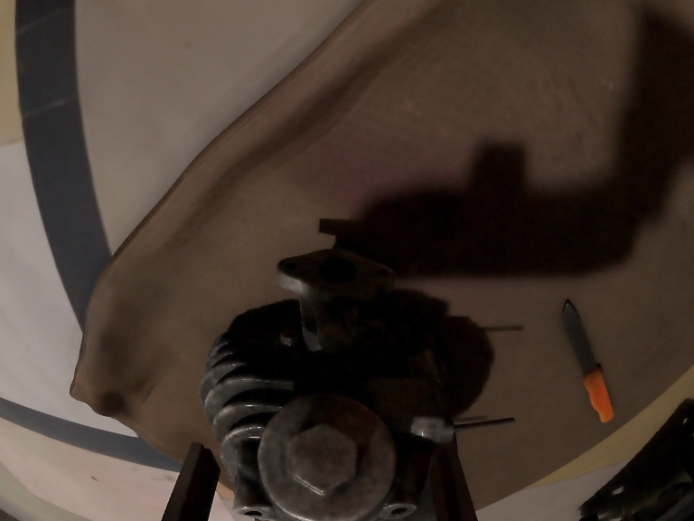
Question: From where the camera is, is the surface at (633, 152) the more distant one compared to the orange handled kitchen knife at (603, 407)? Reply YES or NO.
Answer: NO.

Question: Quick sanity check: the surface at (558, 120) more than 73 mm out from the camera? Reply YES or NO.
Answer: YES.

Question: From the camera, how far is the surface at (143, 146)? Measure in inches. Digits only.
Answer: 7.0

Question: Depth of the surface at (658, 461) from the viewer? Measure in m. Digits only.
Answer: 0.387

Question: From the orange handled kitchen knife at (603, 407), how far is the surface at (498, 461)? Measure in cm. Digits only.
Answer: 12.1

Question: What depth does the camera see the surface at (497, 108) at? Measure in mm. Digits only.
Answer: 164

